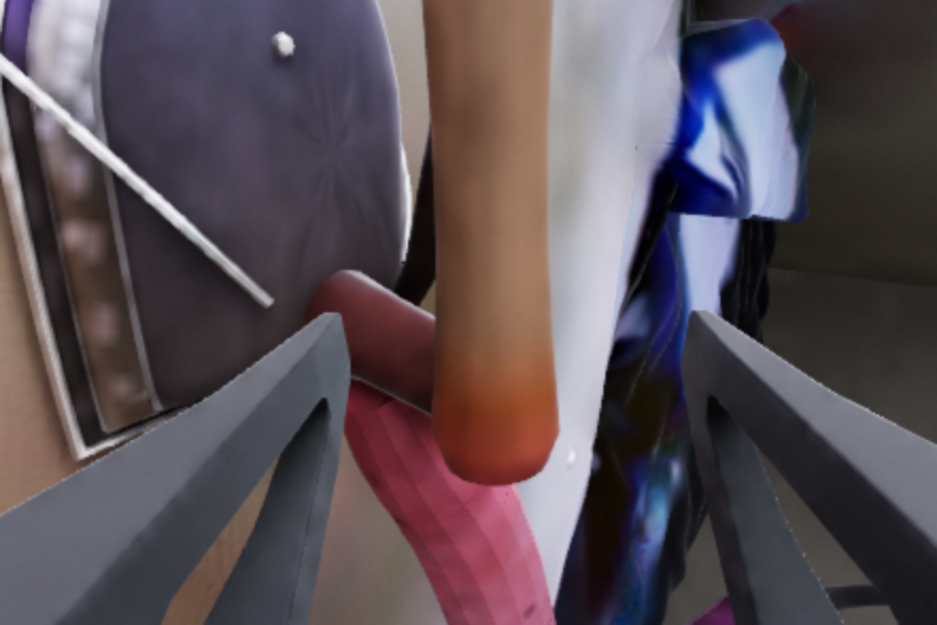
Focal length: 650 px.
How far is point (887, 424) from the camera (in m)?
0.070
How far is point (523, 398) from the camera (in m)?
0.175
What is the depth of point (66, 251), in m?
0.188
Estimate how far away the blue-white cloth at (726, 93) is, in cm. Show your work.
Physical size ≈ 21.4 cm
Endpoints: (720, 216), (731, 19)
Apparent size = √((731 - 720)² + (216 - 19)²) = 197 px
Depth = focal length · physical size / apparent size = 650 · 21.4 / 197 = 70.6 cm
